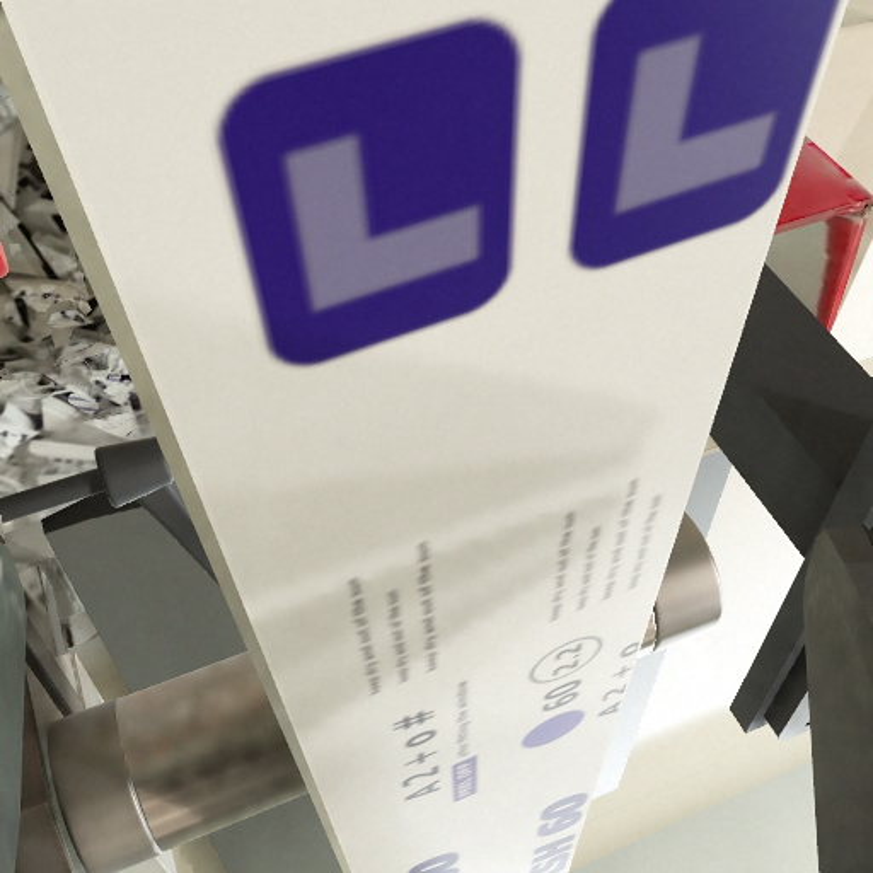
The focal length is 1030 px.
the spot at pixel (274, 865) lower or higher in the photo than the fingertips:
Lower
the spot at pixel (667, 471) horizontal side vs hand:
Right
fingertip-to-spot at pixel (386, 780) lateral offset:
0.6 cm to the left
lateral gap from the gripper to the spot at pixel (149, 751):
5.5 cm to the left
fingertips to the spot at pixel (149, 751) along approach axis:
4.6 cm
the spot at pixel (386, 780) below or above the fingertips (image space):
Below
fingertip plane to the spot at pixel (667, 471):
1.2 cm
